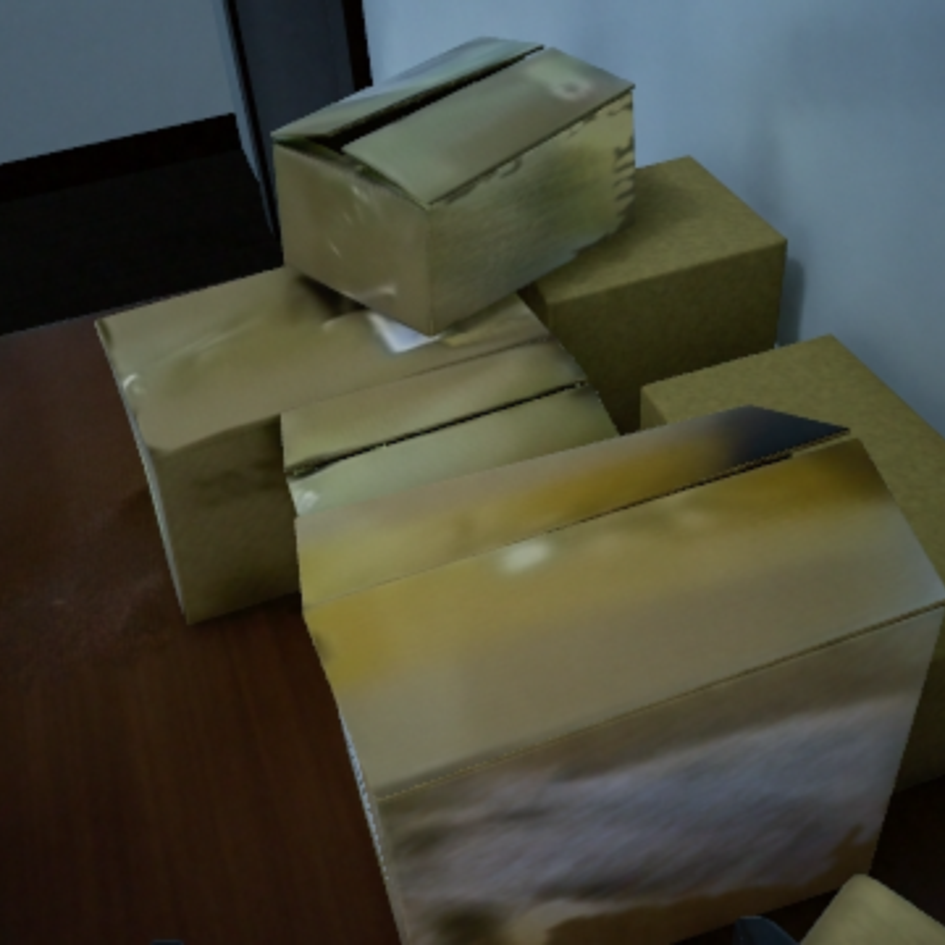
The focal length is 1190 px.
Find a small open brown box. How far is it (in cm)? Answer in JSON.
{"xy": [431, 240], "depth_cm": 41.9}
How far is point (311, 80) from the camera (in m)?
1.460
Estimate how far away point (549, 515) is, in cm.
31.2
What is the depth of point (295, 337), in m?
0.460
